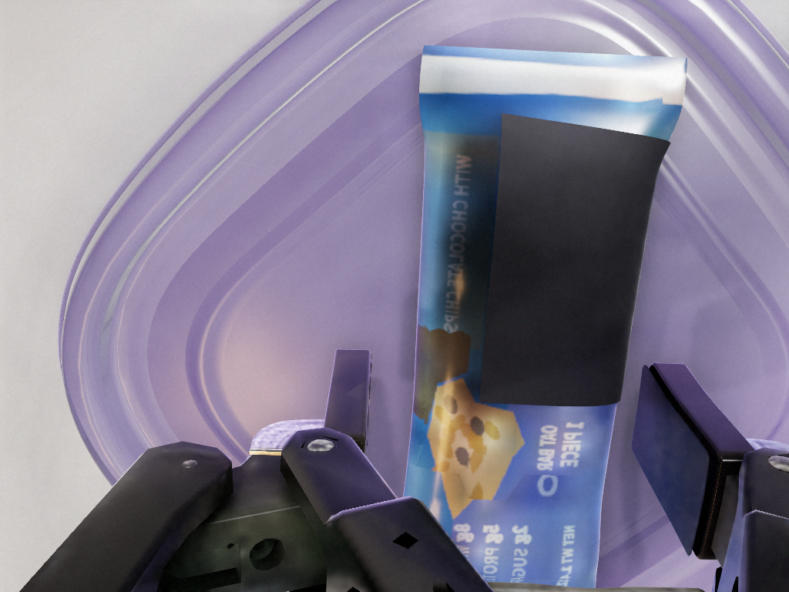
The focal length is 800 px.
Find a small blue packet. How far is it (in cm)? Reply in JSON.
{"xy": [562, 175], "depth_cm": 14.9}
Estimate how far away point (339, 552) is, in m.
0.098
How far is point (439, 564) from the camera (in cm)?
8.9
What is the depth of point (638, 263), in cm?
15.7
